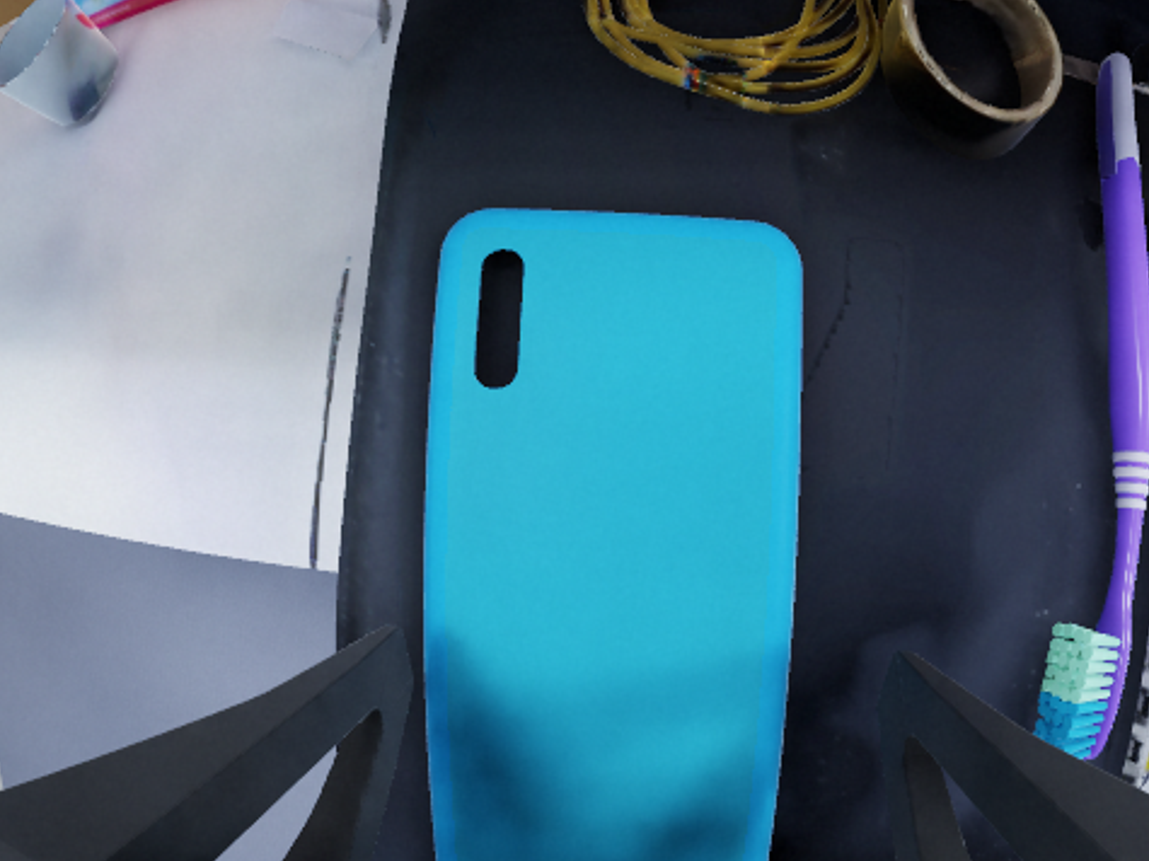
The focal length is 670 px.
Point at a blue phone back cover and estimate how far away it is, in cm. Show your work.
Pixel: (543, 668)
Endpoints: (423, 587), (793, 600)
Apparent size = √((793 - 423)² + (600 - 587)²) = 370 px
Real size ≈ 6.9 cm
Depth = focal length · real size / apparent size = 670 · 6.9 / 370 = 12.5 cm
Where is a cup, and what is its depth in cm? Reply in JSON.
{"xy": [68, 47], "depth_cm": 25.9}
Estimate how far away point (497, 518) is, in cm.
12.0
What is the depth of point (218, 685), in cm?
98.3
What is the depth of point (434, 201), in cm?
13.4
